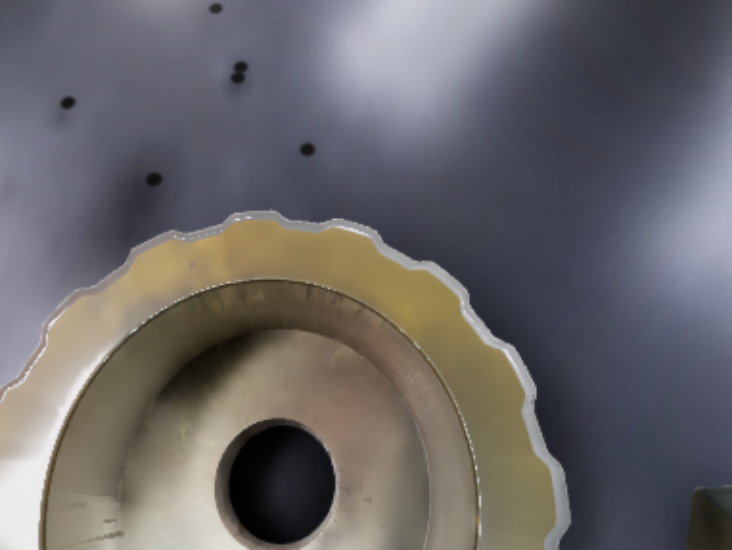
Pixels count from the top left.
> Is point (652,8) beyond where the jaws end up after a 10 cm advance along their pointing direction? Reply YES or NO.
NO
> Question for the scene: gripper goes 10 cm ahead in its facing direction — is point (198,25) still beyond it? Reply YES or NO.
NO
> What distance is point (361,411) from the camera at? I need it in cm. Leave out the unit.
7.4
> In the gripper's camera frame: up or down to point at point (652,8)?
up
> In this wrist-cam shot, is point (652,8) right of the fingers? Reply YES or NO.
YES
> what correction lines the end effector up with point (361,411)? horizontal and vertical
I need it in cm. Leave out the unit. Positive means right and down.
[0.9, -0.7]
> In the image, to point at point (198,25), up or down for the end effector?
up
